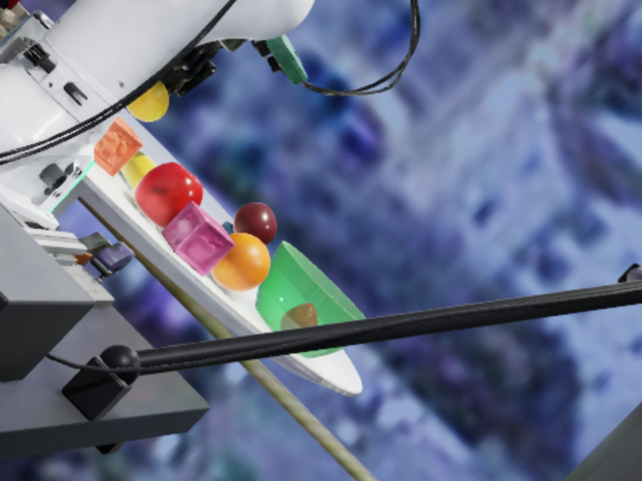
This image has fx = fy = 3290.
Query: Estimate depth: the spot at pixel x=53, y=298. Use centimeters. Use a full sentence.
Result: Along the camera's viewing axis, the spot at pixel x=53, y=298 is 266 cm out.
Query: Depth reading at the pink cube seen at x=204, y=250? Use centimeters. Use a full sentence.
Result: Relative to the camera, the pink cube seen at x=204, y=250 sits at a depth of 376 cm.
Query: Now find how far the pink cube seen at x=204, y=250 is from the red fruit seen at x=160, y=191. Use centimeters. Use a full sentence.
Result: The 3D distance between the red fruit seen at x=160, y=191 and the pink cube seen at x=204, y=250 comes to 9 cm.
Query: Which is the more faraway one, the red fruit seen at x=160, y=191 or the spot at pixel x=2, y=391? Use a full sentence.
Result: Between the red fruit seen at x=160, y=191 and the spot at pixel x=2, y=391, the one lying at greater depth is the red fruit seen at x=160, y=191.
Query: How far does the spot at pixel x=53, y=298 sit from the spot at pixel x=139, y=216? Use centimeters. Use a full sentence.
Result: The spot at pixel x=139, y=216 and the spot at pixel x=53, y=298 are 111 cm apart.
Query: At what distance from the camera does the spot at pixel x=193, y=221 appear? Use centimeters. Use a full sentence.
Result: The spot at pixel x=193, y=221 is at a depth of 377 cm.
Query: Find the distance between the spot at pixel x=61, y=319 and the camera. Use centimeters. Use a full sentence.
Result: From the look of it, the spot at pixel x=61, y=319 is 274 cm from the camera.
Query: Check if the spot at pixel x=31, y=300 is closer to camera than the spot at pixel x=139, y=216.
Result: yes
